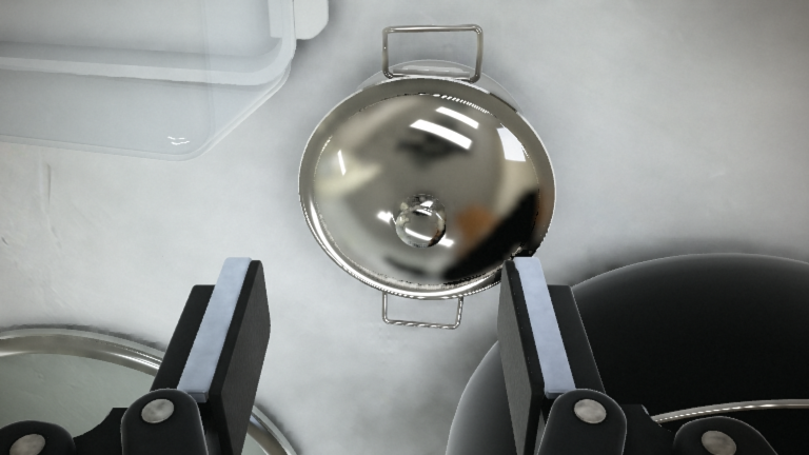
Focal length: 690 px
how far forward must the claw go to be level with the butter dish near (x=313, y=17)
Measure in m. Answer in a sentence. Along the gripper's pointing direction, the butter dish near (x=313, y=17) lies ahead of the fingertips by 0.128 m.
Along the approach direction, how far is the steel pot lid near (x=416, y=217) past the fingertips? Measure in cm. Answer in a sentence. In the gripper's forward direction, the gap from the tips to the steel pot lid near (x=416, y=217) measures 8.0 cm.
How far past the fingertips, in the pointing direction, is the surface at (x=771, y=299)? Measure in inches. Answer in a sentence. Counting only the direction the gripper points, the surface at (x=771, y=299) is ahead of the jaw tips by 2.8 in.
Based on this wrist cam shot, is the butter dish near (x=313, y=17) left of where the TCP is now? Yes
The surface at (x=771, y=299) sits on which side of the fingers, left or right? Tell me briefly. The surface at (x=771, y=299) is positioned to the gripper's right.
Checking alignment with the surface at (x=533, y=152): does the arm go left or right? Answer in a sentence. Horizontally, the surface at (x=533, y=152) is offset from the gripper to the right.
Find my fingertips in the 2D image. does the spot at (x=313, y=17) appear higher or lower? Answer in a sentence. In the 2D image, the spot at (x=313, y=17) appears higher than the fingertips.
